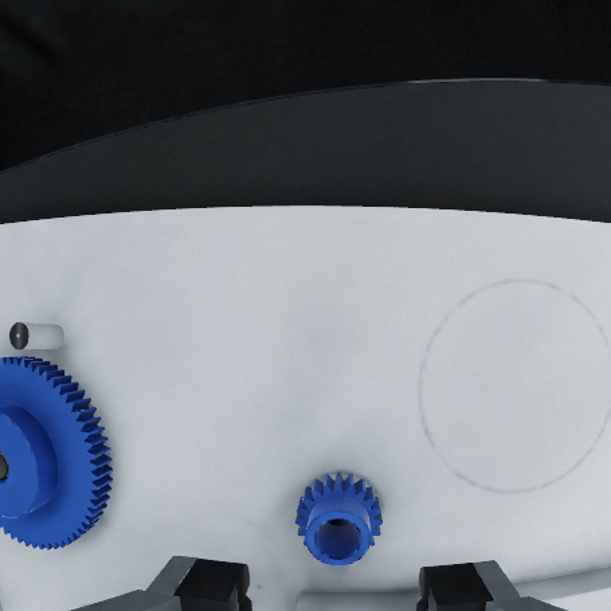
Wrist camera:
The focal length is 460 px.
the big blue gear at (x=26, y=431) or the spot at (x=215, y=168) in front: The big blue gear at (x=26, y=431).
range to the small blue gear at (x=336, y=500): 11 cm.
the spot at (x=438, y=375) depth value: 12 cm.
